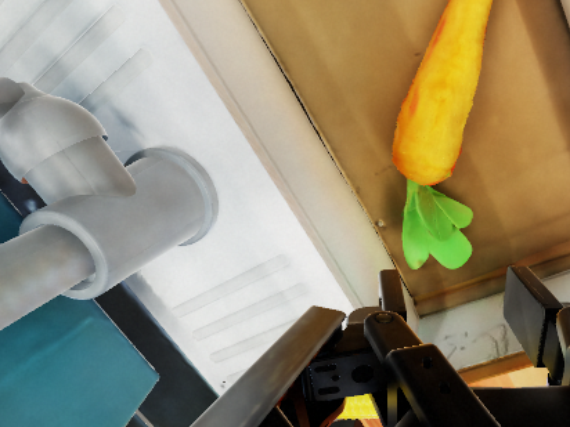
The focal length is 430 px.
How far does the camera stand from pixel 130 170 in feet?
0.66

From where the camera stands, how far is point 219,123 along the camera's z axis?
21.1 cm

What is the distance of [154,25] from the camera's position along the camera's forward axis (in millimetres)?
207

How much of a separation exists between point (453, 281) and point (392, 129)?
11.5 cm

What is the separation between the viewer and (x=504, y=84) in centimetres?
24.1

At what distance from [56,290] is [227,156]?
0.315 feet

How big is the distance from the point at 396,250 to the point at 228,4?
0.602ft

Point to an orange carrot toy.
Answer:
[440, 115]

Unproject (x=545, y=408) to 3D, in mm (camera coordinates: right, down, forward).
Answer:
(55, 41, 77)

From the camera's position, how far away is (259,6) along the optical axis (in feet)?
0.93

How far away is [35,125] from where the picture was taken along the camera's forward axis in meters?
0.17

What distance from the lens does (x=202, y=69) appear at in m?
0.21

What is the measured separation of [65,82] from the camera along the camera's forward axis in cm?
23.1

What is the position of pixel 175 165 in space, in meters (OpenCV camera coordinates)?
(-0.046, -0.017, 0.213)
